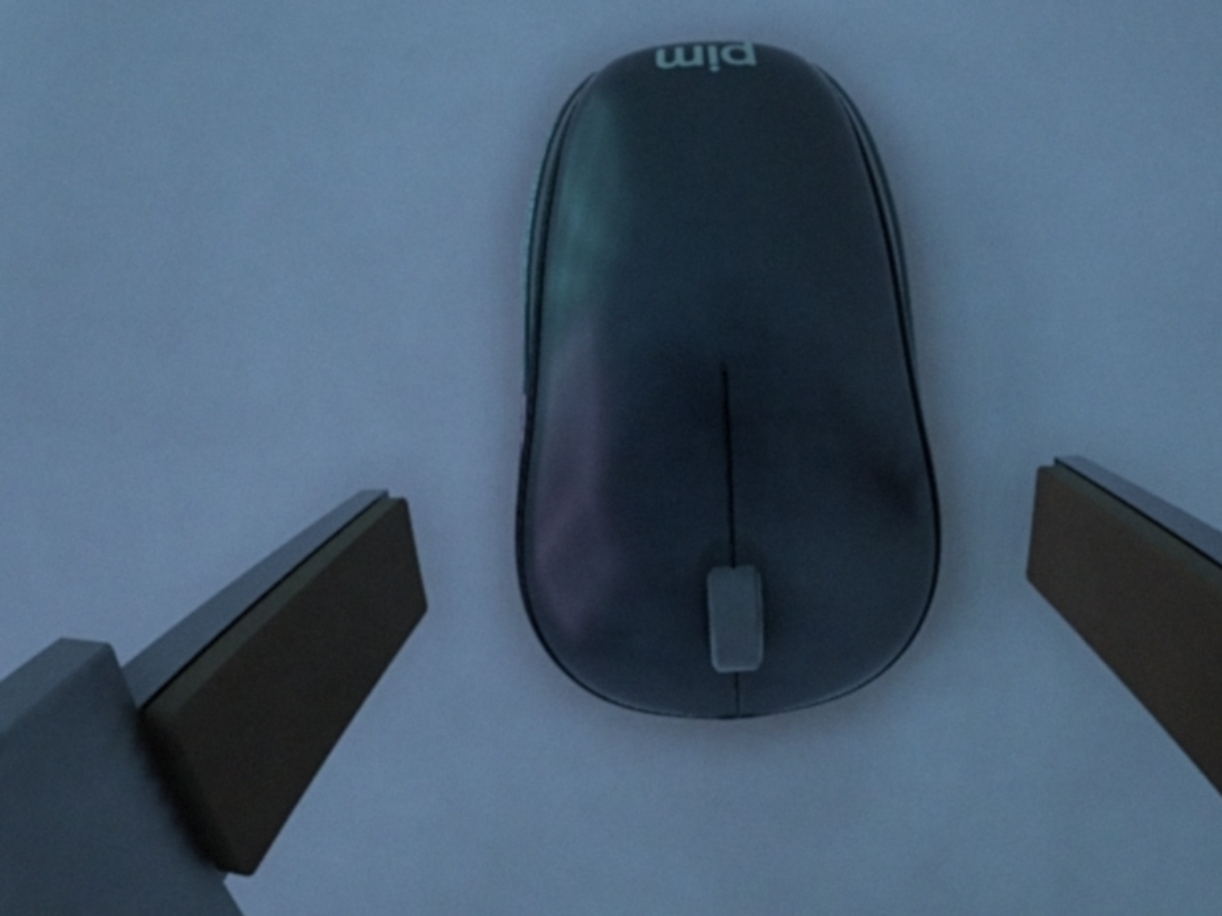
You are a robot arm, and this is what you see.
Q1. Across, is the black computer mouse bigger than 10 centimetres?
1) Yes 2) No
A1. 2

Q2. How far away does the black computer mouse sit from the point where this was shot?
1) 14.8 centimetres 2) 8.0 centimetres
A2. 2

